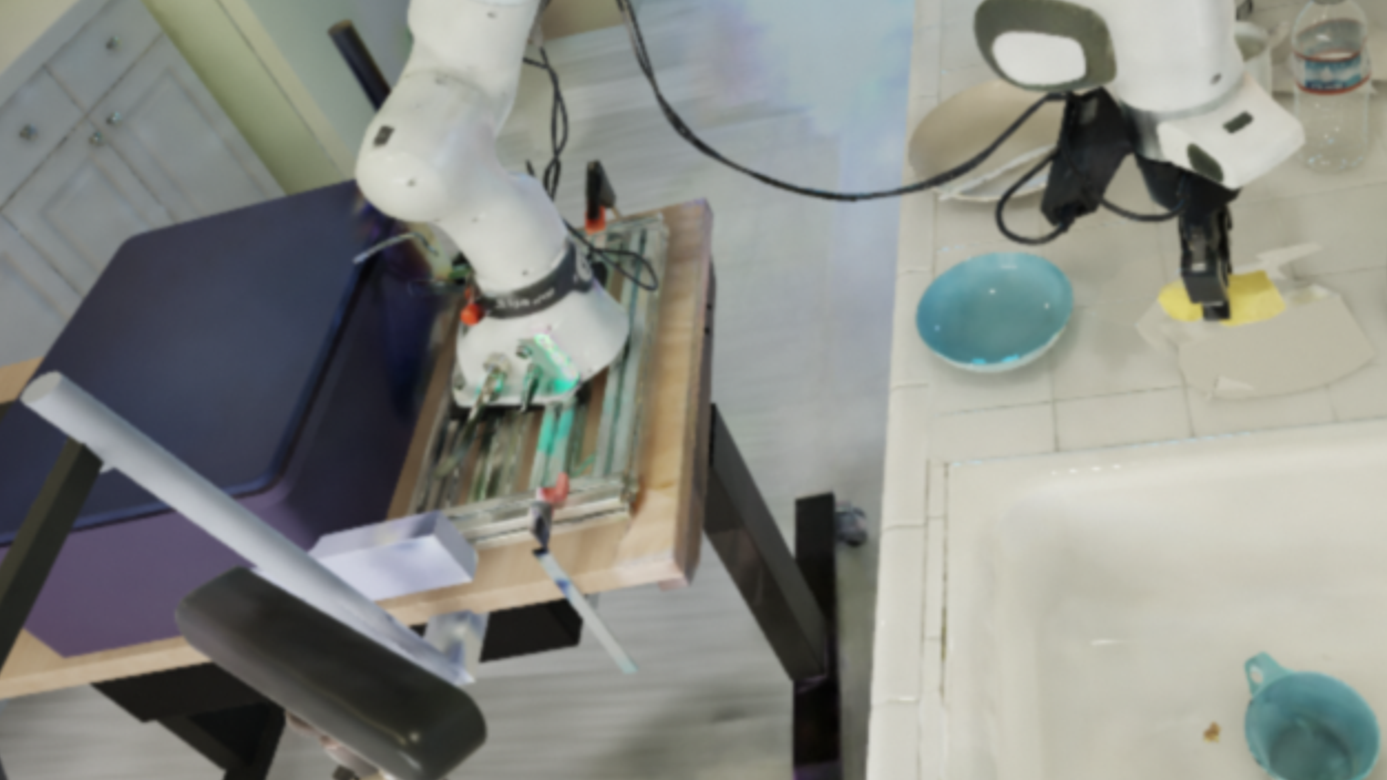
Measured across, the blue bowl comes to 6 inches.
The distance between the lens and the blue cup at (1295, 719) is 38 inches.
